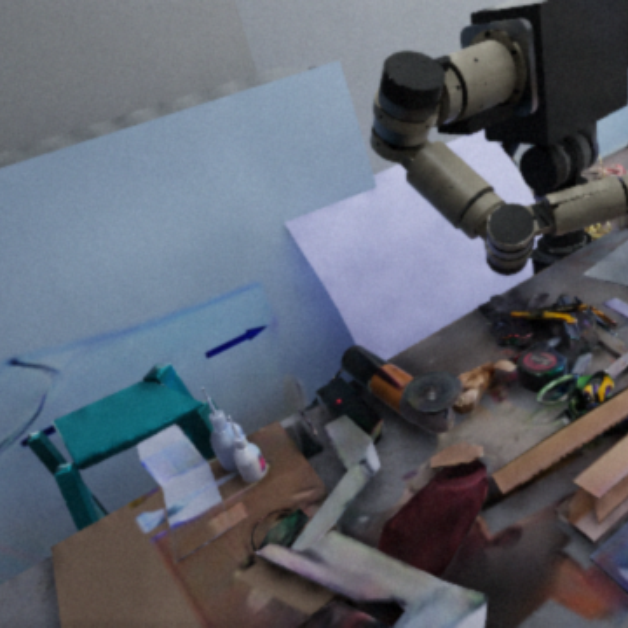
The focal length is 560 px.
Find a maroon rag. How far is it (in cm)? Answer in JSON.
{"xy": [433, 517], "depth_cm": 74.0}
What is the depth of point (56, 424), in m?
1.283
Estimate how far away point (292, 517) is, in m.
0.789
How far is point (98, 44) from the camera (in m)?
1.839
